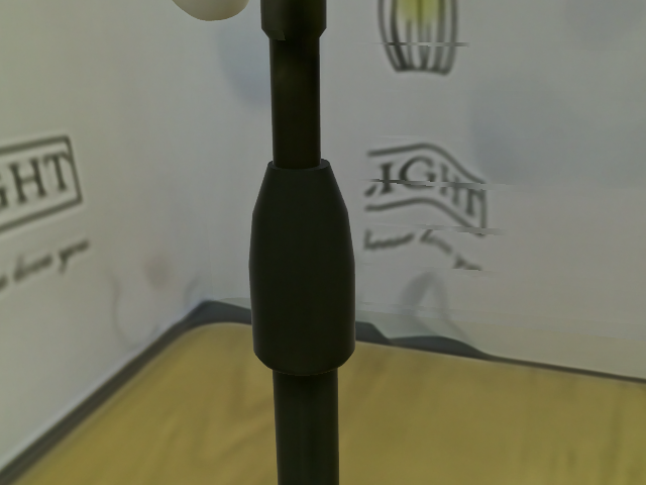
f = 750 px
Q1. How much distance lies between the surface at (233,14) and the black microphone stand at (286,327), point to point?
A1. 11 centimetres.

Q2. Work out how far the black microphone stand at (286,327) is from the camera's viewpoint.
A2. 16 centimetres.

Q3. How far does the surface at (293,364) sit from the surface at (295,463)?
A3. 3 centimetres.

